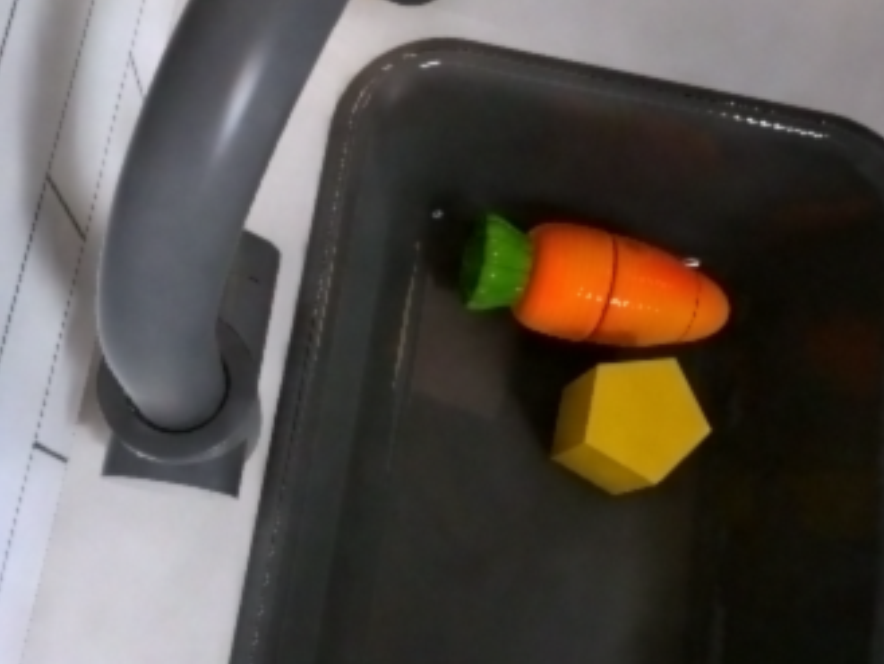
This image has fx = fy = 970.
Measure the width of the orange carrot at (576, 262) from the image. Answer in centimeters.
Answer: Roughly 3.5 cm
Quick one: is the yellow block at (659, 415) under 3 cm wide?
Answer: No
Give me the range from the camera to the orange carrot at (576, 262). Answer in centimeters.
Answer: Roughly 30.1 cm
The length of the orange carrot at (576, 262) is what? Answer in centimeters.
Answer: Roughly 7.6 cm
